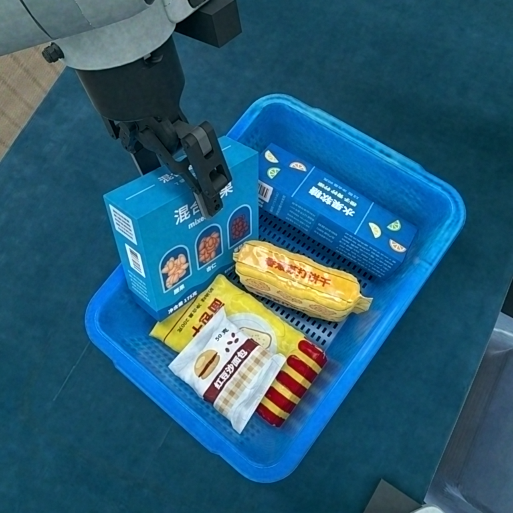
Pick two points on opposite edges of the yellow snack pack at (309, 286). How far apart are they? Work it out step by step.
Real span: about 15.9 cm
Opposite edges: (233, 257), (367, 309)
Span in pixels = sqrt((367 - 233)^2 + (309 - 257)^2) = 144 px
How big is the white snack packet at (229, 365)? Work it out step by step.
Real span: about 9.6 cm
Opposite edges: (196, 335), (263, 396)
Span in pixels = sqrt((263 - 196)^2 + (396 - 335)^2) = 91 px
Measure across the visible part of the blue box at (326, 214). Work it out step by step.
Real span: about 7.3 cm
Opposite edges: (313, 238), (345, 184)
Span in pixels = sqrt((345 - 313)^2 + (238 - 184)^2) = 63 px
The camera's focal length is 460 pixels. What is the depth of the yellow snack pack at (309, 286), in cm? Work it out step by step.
Distance = focal length * real span / span in pixels = 460 * 15.9 / 144 = 50.8 cm
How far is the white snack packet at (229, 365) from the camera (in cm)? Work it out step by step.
Distance = focal length * real span / span in pixels = 460 * 9.6 / 91 = 48.5 cm
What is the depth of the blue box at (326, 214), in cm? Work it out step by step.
Distance = focal length * real span / span in pixels = 460 * 7.3 / 63 = 53.3 cm
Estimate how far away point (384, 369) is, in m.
0.530
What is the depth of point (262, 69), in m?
0.675
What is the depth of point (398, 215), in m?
0.538
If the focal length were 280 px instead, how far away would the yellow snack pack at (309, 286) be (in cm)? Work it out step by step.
Distance = focal length * real span / span in pixels = 280 * 15.9 / 144 = 30.9 cm
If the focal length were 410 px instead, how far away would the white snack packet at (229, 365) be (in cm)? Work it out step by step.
Distance = focal length * real span / span in pixels = 410 * 9.6 / 91 = 43.3 cm
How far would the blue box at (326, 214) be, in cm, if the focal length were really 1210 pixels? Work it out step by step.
Distance = focal length * real span / span in pixels = 1210 * 7.3 / 63 = 140.2 cm
